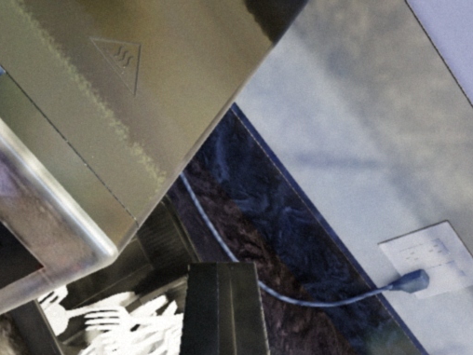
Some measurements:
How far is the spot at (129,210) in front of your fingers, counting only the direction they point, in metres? 0.20
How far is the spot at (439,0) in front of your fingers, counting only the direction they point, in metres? 0.32
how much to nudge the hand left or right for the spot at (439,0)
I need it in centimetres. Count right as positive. +15
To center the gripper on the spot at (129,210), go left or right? left
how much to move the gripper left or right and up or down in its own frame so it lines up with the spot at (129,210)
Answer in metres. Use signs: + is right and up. -0.04, -0.04
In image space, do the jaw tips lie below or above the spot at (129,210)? below
